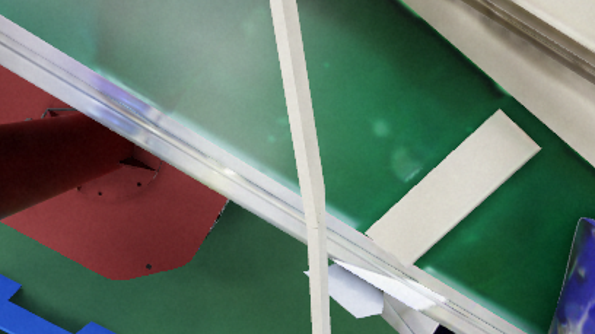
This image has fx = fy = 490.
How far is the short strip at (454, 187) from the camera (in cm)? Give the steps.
Real span ≈ 14.5 cm
Endpoints: (386, 250), (520, 128)
Apparent span = sqrt((520 - 386)^2 + (250 - 128)^2) = 181 px
Distance = focal length * real span / apparent span = 490 * 14.5 / 181 = 39.3 cm
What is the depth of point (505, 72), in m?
0.380
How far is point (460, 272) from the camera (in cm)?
42.0
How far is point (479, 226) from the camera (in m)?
0.411
